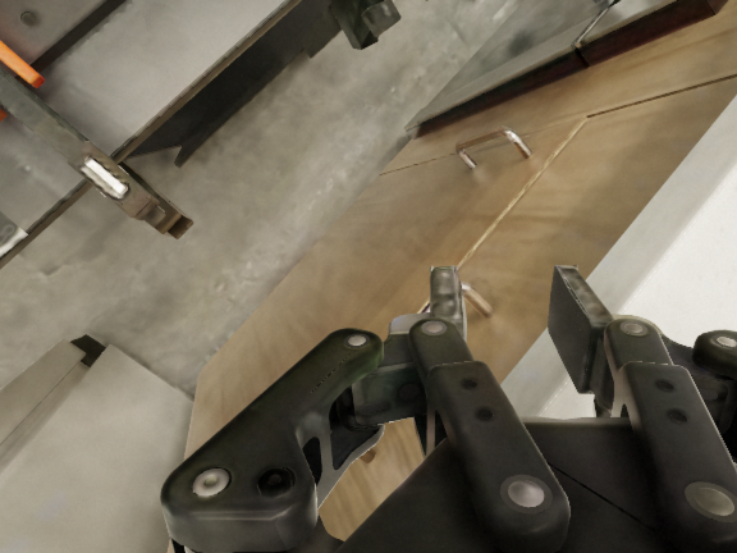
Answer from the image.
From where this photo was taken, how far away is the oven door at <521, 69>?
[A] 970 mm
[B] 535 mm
B
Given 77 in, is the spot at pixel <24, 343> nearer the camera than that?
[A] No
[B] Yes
B
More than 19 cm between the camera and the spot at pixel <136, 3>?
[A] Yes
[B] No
A
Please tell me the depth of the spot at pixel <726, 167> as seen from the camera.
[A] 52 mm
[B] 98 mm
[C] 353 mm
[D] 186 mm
D
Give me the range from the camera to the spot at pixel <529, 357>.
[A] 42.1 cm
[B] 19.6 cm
B
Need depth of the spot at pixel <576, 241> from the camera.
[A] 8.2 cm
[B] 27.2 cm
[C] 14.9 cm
B
